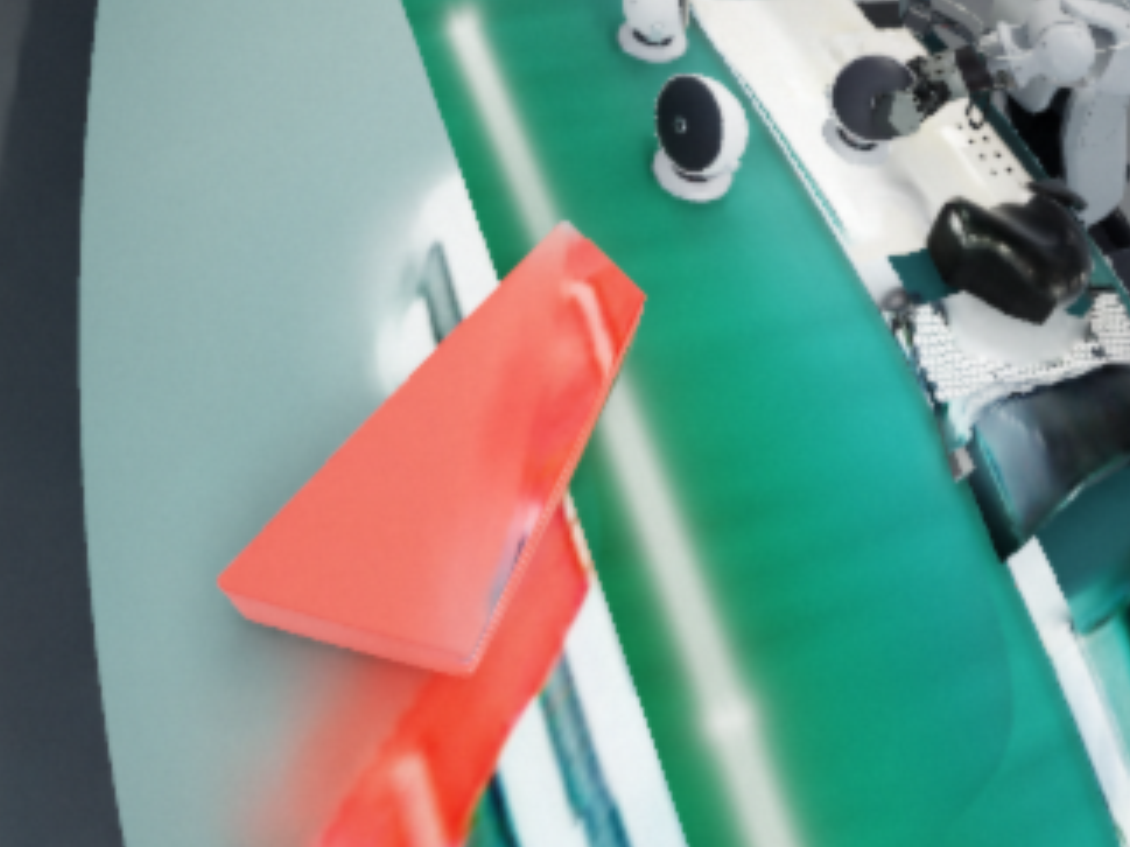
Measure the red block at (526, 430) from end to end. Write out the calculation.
Real size ~ 40.9 cm
Endpoints: (329, 641), (643, 307)
Size in pixels = sqrt((643 - 329)**2 + (641 - 307)**2) = 458 px
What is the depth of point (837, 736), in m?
0.708
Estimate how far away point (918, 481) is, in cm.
83.7
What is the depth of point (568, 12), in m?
1.207
